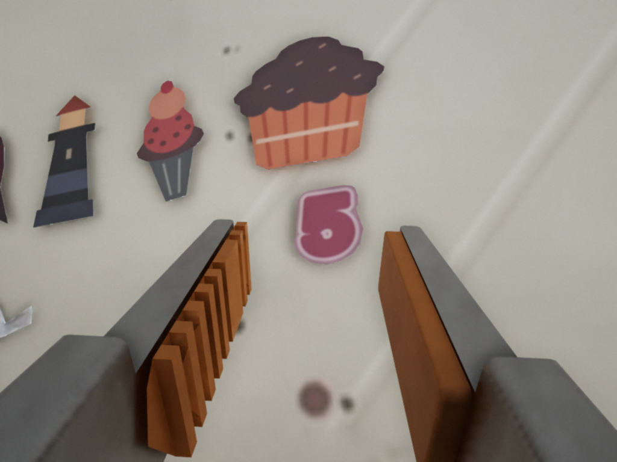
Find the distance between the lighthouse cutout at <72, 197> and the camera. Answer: 0.126 metres
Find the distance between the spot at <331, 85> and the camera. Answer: 0.117 metres
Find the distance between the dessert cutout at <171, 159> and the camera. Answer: 0.122 metres
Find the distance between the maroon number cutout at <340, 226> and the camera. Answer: 0.105 metres
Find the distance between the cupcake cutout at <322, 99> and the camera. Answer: 0.117 metres
